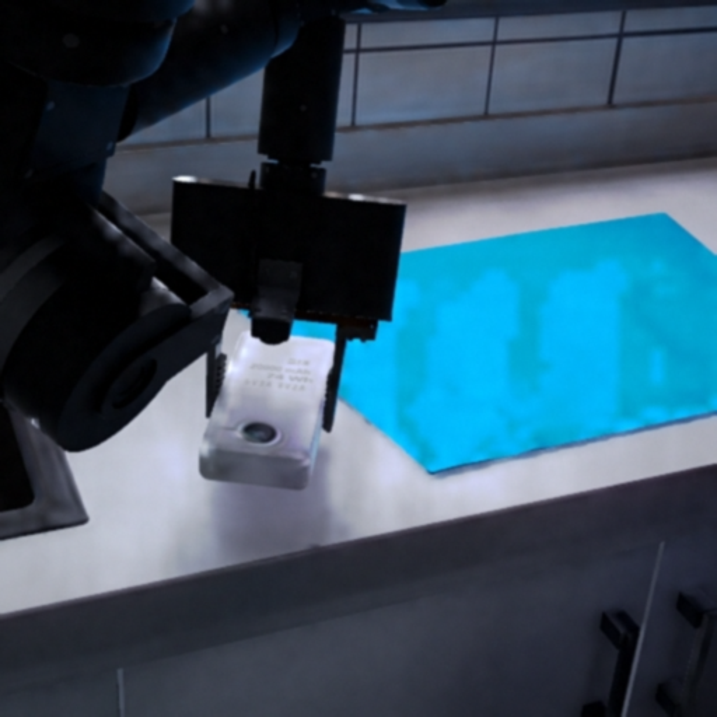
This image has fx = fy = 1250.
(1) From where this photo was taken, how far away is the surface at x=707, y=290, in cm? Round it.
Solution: 109 cm
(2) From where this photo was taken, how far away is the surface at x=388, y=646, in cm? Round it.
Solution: 86 cm
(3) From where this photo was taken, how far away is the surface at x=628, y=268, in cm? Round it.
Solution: 112 cm
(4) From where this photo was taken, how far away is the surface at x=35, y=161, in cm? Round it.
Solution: 44 cm
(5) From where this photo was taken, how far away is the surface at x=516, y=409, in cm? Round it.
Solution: 90 cm
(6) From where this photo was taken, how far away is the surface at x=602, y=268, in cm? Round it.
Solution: 112 cm
